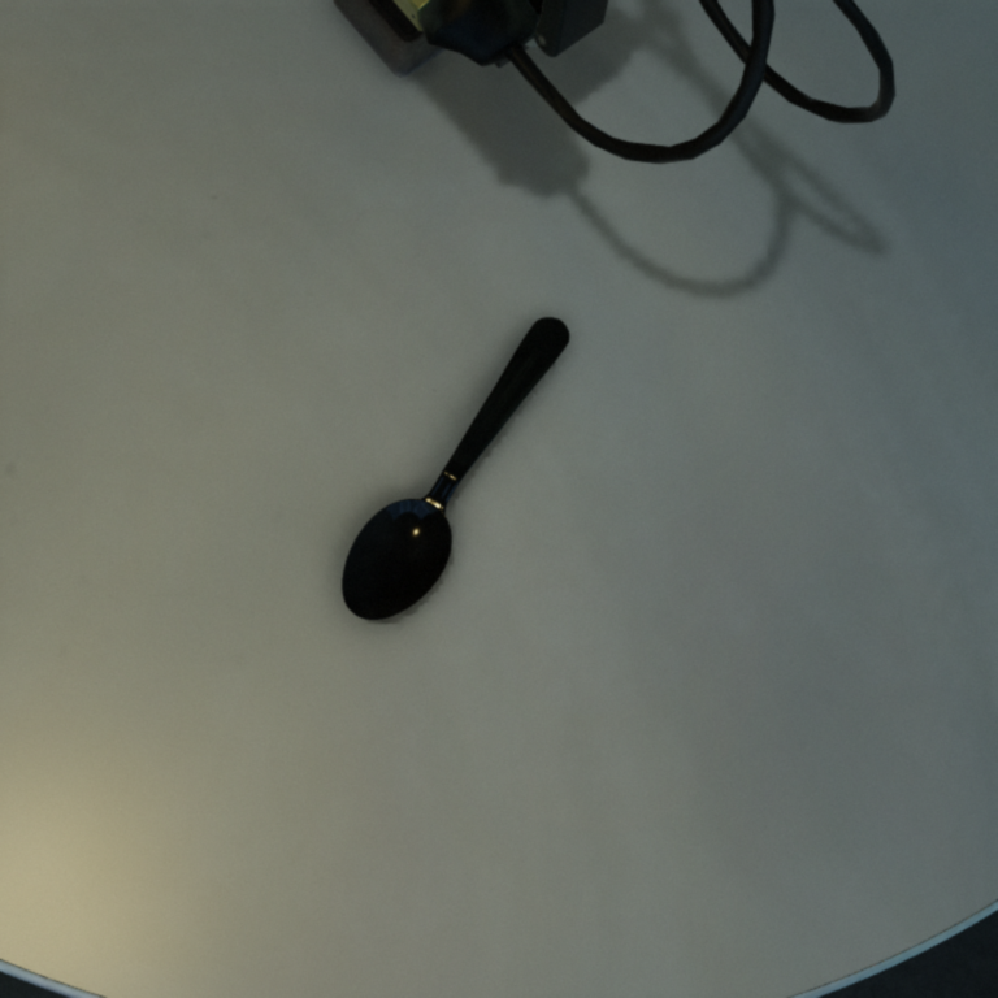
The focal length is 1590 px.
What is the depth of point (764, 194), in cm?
71.0
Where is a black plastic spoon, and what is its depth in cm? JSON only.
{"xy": [387, 586], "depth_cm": 63.6}
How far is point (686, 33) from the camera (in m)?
0.724
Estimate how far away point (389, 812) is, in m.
0.620
